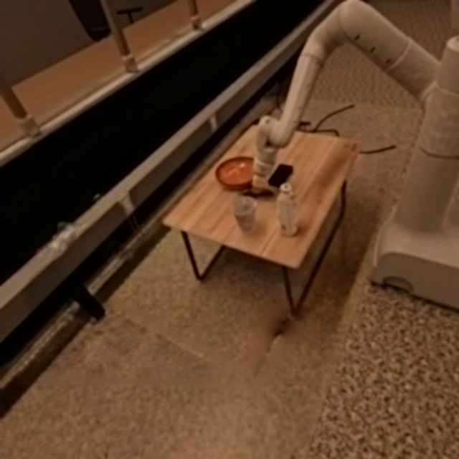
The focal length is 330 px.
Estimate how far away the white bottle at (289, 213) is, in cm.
113.8
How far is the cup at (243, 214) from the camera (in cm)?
123.1
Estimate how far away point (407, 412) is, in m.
1.18
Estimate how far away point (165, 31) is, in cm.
235.9
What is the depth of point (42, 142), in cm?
141.4
